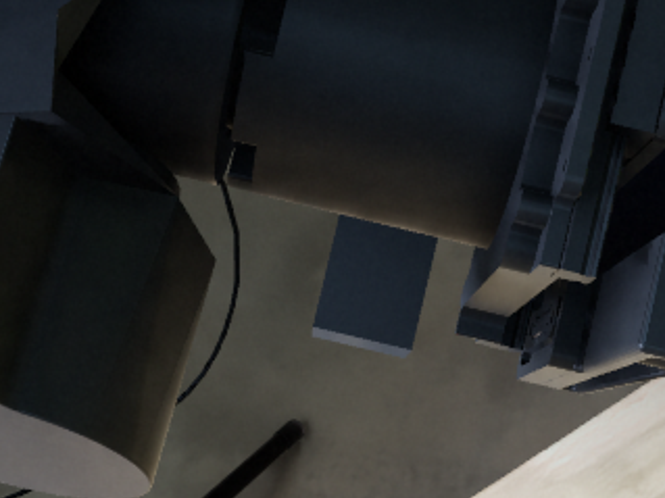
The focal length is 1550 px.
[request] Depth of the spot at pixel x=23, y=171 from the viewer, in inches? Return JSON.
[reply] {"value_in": 10.1}
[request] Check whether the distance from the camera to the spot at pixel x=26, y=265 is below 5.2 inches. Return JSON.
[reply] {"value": false}
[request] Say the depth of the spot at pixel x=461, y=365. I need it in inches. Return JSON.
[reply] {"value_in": 45.5}
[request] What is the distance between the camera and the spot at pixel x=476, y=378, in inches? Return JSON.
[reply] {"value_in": 45.2}
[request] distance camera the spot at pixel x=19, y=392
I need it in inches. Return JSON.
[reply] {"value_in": 10.0}
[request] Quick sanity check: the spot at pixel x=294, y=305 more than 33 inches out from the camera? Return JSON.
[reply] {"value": true}
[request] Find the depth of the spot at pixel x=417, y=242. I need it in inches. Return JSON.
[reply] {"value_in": 15.1}
